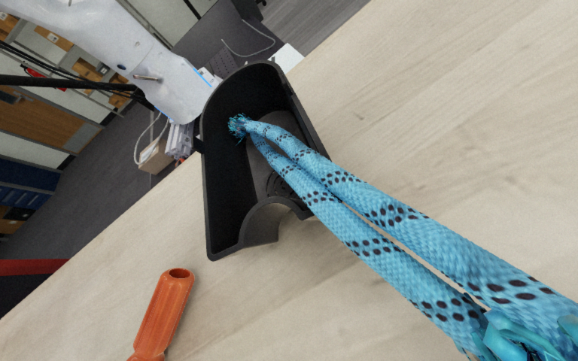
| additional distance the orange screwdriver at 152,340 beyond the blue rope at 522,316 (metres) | 0.109 |
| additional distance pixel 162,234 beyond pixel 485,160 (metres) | 0.120 |
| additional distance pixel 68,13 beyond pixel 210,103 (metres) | 0.103 |
